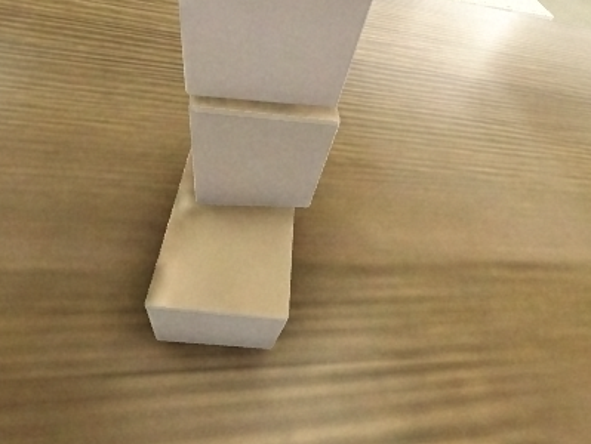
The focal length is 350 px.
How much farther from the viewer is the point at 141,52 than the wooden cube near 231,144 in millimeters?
85mm

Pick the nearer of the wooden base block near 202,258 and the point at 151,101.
the wooden base block near 202,258

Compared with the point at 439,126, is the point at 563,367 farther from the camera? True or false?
false

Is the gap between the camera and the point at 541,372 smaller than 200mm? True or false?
true

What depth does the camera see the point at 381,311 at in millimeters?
105mm

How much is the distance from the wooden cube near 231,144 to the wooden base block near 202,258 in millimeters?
26mm

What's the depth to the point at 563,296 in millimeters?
120mm

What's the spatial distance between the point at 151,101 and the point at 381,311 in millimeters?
117mm

